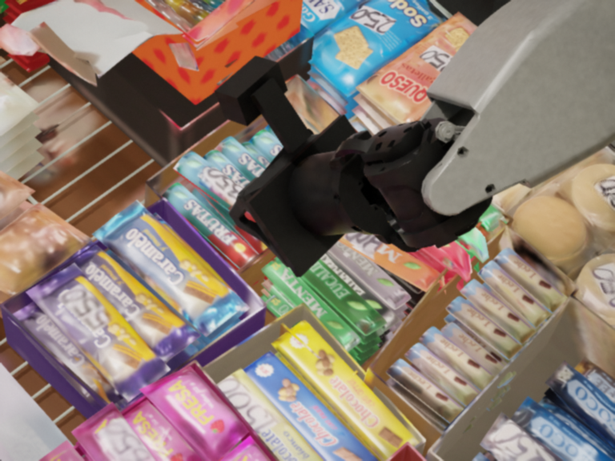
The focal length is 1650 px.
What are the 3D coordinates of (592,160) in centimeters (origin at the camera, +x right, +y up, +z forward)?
(22.9, 5.6, 132.6)

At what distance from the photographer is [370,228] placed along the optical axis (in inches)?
42.77

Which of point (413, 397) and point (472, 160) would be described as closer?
point (472, 160)

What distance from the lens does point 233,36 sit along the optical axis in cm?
125.4

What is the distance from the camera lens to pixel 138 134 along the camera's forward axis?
133.9 cm

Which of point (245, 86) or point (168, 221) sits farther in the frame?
point (168, 221)

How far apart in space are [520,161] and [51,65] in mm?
519

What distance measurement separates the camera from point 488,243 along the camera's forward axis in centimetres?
124.8

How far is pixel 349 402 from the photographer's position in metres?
1.185

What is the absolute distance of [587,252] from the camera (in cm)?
127.5

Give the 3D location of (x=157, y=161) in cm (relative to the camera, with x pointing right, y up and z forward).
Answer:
(-12.2, 5.6, 134.1)

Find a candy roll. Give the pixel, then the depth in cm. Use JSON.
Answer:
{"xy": [194, 171], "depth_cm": 126.0}

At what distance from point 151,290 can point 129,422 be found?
126mm

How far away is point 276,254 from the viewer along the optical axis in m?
1.170

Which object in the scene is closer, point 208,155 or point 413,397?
point 413,397

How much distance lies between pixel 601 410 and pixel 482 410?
8.7cm

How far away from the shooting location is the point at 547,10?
1.013 meters

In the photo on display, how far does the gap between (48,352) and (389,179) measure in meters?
0.306
